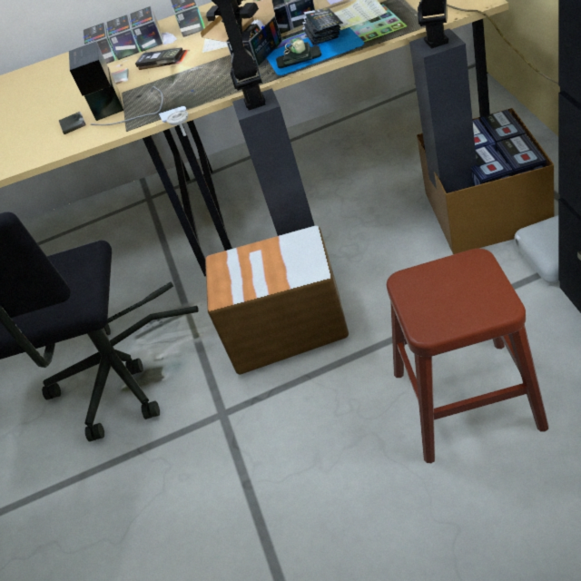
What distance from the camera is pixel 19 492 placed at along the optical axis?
238.2 cm

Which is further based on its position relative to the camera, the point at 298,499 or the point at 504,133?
the point at 504,133

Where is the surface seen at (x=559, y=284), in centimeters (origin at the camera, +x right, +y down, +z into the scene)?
(92.4, -2.0, 244.8)

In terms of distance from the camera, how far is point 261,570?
1.965m

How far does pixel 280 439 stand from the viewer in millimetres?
2270

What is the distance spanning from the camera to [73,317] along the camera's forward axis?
7.129 ft

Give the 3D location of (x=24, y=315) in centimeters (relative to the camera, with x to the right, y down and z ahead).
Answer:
(-83.5, 7.8, 224.2)

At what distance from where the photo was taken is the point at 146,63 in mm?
2746

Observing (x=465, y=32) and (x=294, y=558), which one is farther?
(x=465, y=32)

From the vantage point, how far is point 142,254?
3199 mm

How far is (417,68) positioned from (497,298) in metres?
0.935

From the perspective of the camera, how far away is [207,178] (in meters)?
3.221

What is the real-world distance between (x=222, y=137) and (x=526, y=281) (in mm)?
1809

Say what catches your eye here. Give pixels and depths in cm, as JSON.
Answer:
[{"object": "large black box", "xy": [86, 67], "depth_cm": 240.8}, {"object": "blue mat", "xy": [344, 39], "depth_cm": 249.3}, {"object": "brown box", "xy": [270, 283], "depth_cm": 230.8}, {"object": "swivel chair", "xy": [64, 290], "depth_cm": 198.5}, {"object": "black mesh mat", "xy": [141, 103], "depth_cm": 254.1}, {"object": "dark blue box", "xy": [502, 127], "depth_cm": 269.3}]

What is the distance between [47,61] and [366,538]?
2.387 m

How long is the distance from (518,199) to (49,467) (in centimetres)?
188.5

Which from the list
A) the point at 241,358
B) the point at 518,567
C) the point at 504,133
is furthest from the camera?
the point at 504,133

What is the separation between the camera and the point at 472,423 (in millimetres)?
2136
